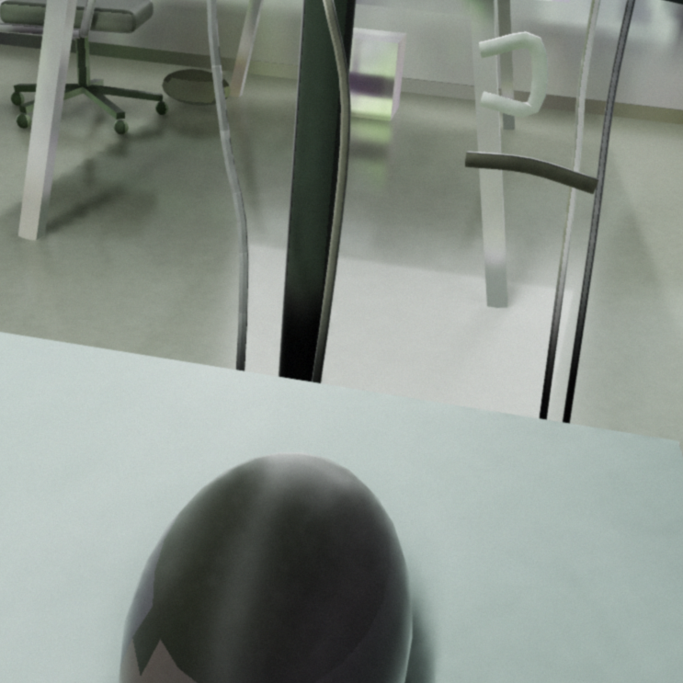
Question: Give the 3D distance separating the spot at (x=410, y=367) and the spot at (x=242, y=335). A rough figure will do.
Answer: Roughly 137 cm.

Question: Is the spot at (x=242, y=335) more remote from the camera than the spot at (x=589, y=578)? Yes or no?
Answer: yes

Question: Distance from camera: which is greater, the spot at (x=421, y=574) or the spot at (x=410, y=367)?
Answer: That would be the spot at (x=410, y=367).

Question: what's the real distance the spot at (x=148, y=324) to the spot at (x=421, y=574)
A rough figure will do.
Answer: Around 182 cm, point to point.

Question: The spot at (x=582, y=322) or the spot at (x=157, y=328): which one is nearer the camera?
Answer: The spot at (x=582, y=322) is closer.

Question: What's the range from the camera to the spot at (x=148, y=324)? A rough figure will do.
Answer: Roughly 199 cm from the viewpoint.

